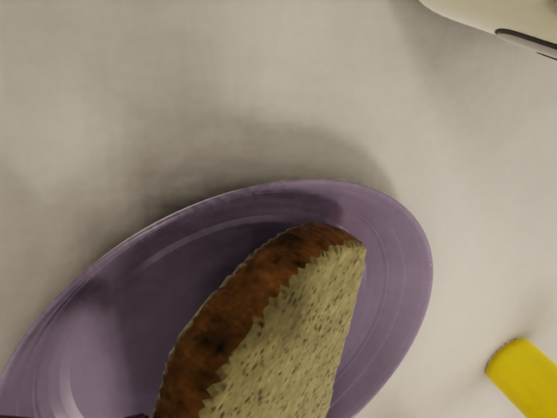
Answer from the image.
In this image, the depth of the bread slice at pixel 248,372 is roughly 0.146 m.
In this image, the depth of pixel 135,118 is roughly 0.151 m.
In this image, the depth of pixel 53,405 is roughly 0.190 m.
